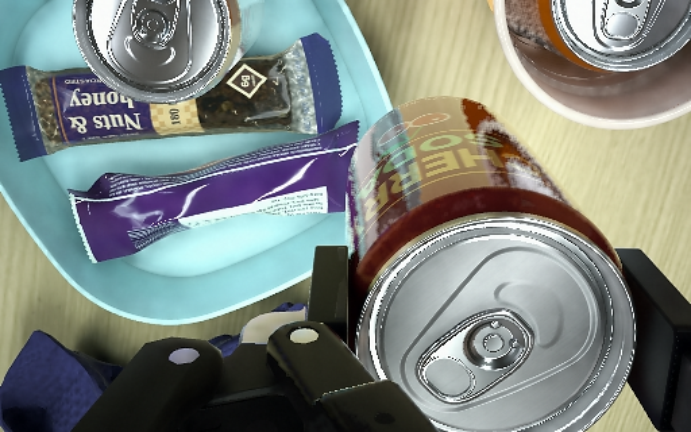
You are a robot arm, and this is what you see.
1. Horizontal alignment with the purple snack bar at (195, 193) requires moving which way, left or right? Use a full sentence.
From the hand's current position, the purple snack bar at (195, 193) is to the left.
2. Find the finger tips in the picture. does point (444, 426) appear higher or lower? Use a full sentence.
In the picture, point (444, 426) appears lower than the finger tips.
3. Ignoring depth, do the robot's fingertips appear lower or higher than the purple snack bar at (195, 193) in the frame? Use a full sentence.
In the frame, the robot's fingertips appear lower than the purple snack bar at (195, 193).
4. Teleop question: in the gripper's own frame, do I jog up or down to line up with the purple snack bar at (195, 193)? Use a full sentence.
To aim directly at the purple snack bar at (195, 193), the end effector must shift, in its own frame, down.
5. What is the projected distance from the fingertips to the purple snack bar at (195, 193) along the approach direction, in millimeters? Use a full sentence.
The axial distance from the jaws to the purple snack bar at (195, 193) is 179 mm.
